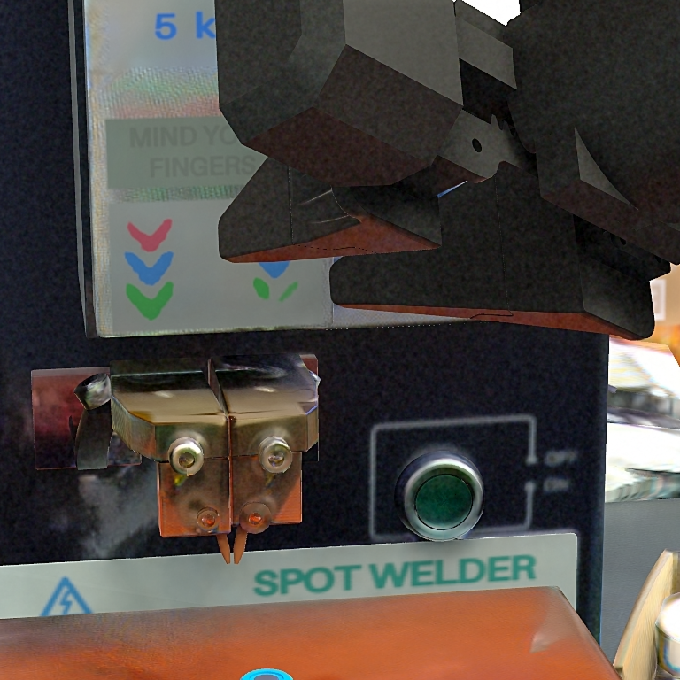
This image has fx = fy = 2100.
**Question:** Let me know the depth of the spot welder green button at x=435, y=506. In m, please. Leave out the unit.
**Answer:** 0.763

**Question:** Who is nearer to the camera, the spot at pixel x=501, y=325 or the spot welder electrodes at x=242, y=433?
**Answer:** spot welder electrodes at x=242, y=433

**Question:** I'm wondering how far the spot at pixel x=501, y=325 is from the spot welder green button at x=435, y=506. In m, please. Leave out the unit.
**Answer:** 0.070

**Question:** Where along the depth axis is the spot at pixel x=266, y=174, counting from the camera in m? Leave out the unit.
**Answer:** 0.478

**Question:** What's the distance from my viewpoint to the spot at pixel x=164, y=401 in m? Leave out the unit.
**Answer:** 0.611

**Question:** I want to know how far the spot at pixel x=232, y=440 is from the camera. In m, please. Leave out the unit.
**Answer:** 0.595

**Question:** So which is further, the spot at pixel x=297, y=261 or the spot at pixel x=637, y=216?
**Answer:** spot at pixel x=297, y=261

